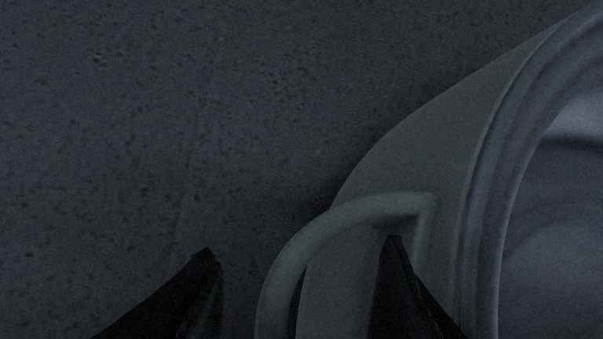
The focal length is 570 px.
[request] What distance is pixel x=138, y=251 from the camera at? Answer in inches.
[reply] 9.1
[request] What's the depth of pixel x=312, y=321 in this frame? Answer in inches.
[reply] 7.6
[request] Estimate the camera's range to pixel x=185, y=291. Answer in inches.
[reply] 3.5
[request] need distance pixel x=583, y=242 to pixel x=343, y=302
Answer in inches.
[reply] 4.8
[request] Need depth of pixel x=583, y=242 from the camera. Answer in inches.
[reply] 9.3
